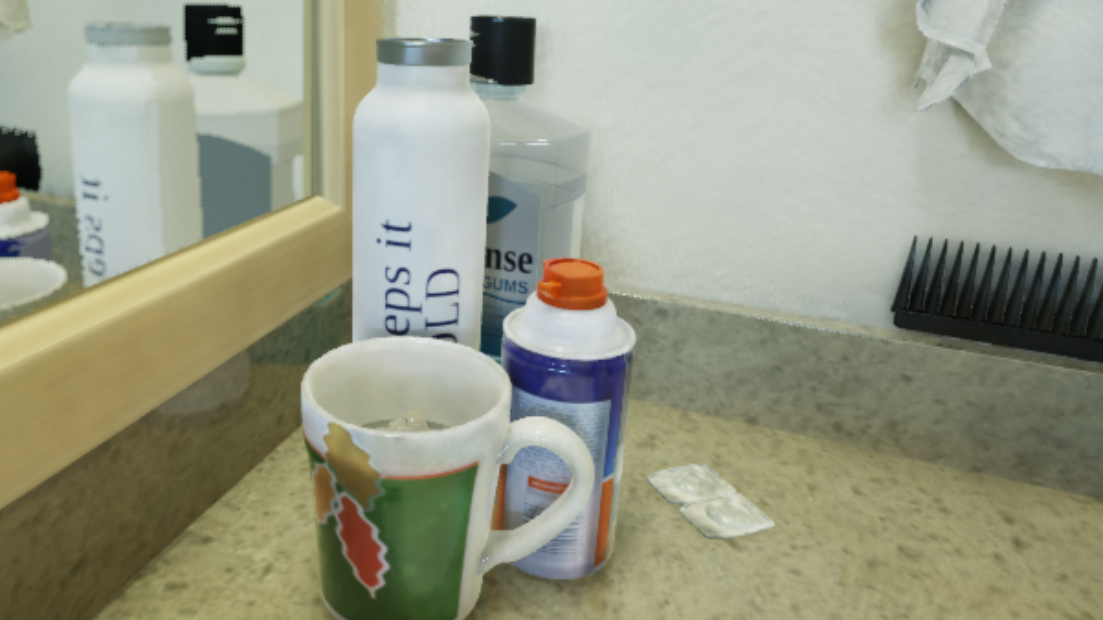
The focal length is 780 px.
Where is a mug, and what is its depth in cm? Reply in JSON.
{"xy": [408, 545], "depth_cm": 31.8}
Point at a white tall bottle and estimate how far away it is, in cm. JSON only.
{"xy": [419, 254], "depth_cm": 39.6}
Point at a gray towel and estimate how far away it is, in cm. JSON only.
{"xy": [1010, 15], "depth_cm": 40.8}
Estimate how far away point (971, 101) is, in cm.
43.8
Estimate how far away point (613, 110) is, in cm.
53.5
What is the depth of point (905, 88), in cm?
46.7
